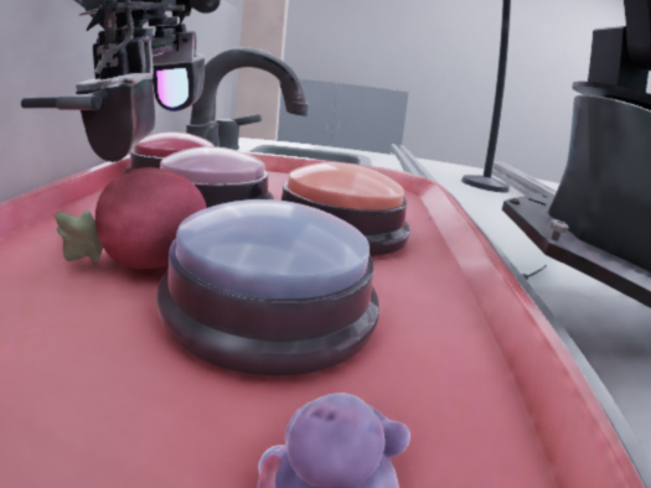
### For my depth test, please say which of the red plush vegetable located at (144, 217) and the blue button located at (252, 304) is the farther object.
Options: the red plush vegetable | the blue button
the red plush vegetable

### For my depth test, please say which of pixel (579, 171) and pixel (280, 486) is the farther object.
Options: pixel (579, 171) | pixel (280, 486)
pixel (579, 171)

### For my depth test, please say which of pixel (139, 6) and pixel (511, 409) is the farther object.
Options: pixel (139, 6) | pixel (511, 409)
pixel (139, 6)

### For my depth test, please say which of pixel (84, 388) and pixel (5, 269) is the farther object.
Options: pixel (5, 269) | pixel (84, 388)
pixel (5, 269)

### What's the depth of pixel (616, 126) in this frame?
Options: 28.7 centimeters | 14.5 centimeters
14.5 centimeters

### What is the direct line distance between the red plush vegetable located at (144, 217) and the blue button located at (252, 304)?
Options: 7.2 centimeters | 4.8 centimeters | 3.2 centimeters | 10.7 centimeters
7.2 centimeters

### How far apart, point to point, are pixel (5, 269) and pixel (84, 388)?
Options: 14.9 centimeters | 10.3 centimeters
10.3 centimeters

